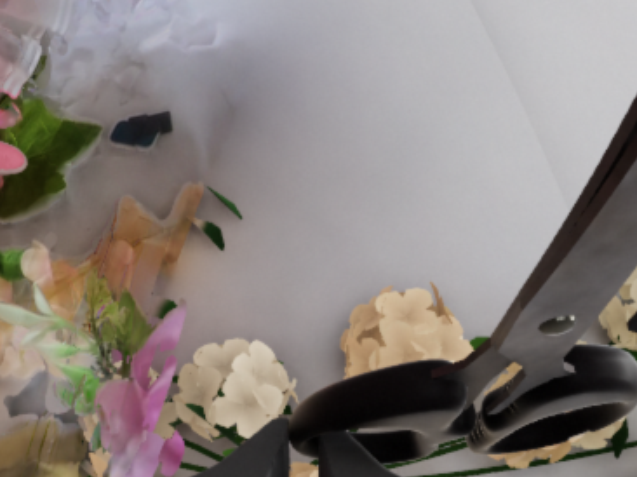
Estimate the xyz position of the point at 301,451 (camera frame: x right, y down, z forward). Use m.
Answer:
(-0.003, 0.039, 0.101)

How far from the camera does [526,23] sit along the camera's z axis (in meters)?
0.468

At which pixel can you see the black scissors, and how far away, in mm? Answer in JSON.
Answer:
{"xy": [592, 255], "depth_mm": 41}

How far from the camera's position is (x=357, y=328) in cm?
29.4

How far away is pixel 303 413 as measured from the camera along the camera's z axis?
0.088m

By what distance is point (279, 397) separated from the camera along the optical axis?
255 mm

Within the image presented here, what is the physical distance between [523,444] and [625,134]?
102 mm

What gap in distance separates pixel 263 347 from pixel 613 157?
0.250 meters

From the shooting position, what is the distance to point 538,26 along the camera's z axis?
465 mm

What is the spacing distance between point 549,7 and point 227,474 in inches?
20.92

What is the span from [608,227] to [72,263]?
330 mm

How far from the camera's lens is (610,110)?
408 mm

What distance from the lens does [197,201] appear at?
370 mm

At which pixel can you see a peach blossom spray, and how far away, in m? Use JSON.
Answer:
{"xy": [30, 476], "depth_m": 0.261}

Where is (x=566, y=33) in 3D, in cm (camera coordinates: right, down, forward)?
(22.4, -17.7, 45.9)

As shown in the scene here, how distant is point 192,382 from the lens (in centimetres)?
26.0
